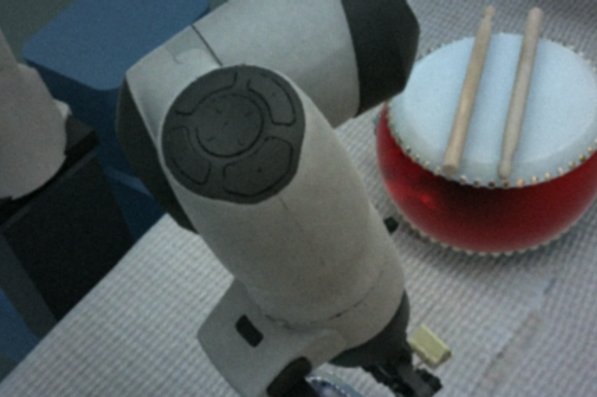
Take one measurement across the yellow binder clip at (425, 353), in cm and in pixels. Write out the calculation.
True size ≈ 3.2 cm
Edges: (411, 338), (438, 366)
Apparent size = √((438 − 411)² + (366 − 338)²) = 39 px
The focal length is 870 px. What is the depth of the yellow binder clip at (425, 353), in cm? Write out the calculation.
Depth = focal length × true size ÷ apparent size = 870 × 3.2 ÷ 39 = 71.4 cm
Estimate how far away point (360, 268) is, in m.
0.468
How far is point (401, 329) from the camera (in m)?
0.556
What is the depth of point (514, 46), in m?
0.879
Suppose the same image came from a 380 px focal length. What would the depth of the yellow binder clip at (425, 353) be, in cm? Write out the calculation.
Depth = focal length × true size ÷ apparent size = 380 × 3.2 ÷ 39 = 31.2 cm
